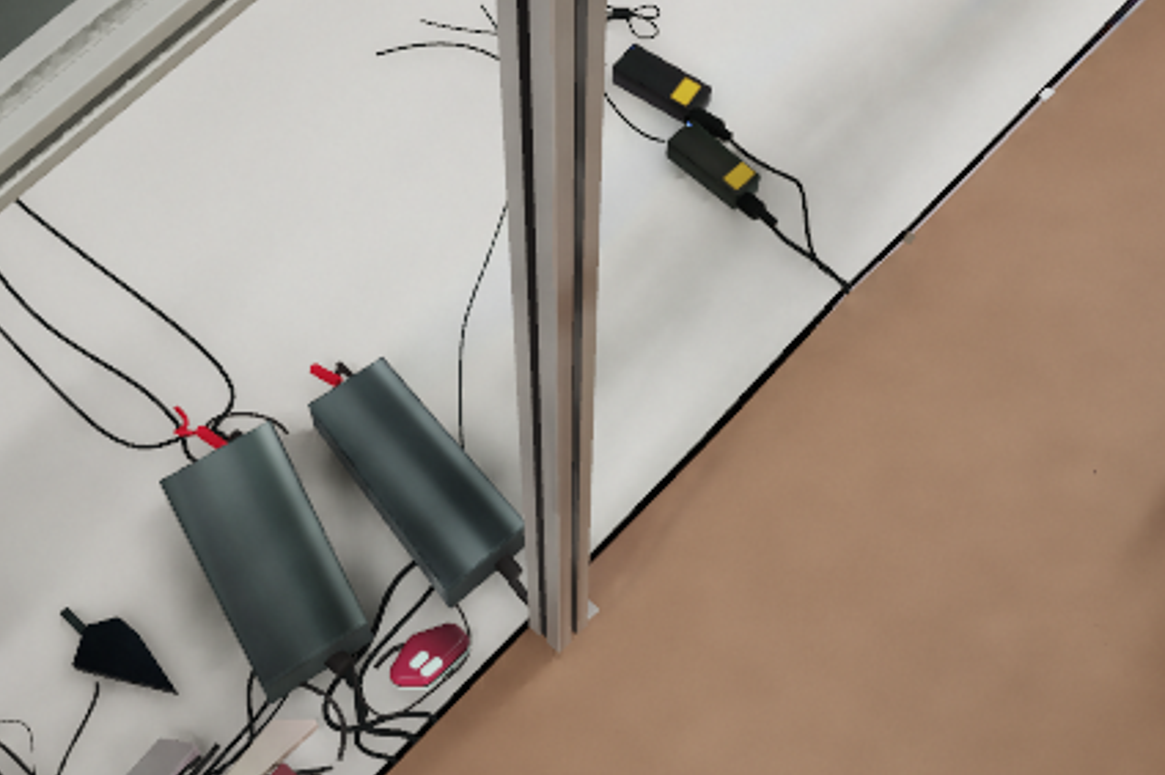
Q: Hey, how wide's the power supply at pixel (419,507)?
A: Somewhere near 0.10 meters.
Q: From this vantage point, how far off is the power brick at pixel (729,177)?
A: 2.07 meters from the camera.
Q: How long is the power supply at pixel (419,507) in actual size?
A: Best guess, 0.24 meters.
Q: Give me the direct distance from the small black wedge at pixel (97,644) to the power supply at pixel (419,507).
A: The distance is about 0.32 meters.
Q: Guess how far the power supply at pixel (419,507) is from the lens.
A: Its depth is about 1.89 meters.
